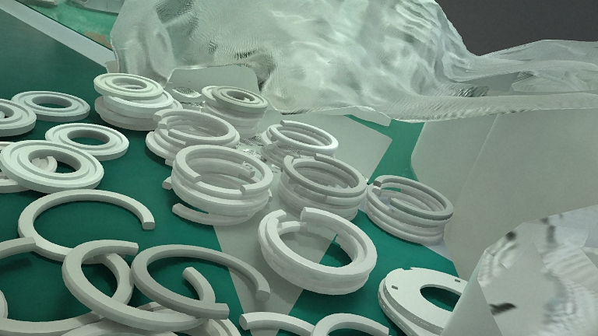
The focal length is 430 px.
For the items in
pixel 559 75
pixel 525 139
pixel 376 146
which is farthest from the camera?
pixel 376 146

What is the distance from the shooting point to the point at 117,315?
4.47 inches

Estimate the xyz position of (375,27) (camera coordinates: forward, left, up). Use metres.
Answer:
(0.318, -0.057, 0.105)

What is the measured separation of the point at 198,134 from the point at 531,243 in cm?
20.9

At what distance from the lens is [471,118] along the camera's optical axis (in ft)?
0.878

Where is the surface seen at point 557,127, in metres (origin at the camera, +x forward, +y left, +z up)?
(0.165, -0.100, 0.015)

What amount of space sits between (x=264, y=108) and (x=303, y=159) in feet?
0.203

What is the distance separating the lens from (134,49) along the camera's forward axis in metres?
0.301

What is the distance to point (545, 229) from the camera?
4.33 inches

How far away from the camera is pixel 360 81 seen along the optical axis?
10.48 inches

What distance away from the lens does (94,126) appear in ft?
0.808

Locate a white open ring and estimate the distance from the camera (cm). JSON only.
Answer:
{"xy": [169, 296], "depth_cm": 12.7}

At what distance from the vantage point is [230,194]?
19.1cm

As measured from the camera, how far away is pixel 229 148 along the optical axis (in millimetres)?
229

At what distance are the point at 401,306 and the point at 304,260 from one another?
1.65 inches

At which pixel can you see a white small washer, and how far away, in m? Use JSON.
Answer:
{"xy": [207, 91], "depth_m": 0.302}

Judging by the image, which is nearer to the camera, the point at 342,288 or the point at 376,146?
the point at 342,288

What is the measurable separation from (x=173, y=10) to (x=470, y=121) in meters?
0.228

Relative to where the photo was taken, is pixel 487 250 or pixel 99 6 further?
pixel 99 6
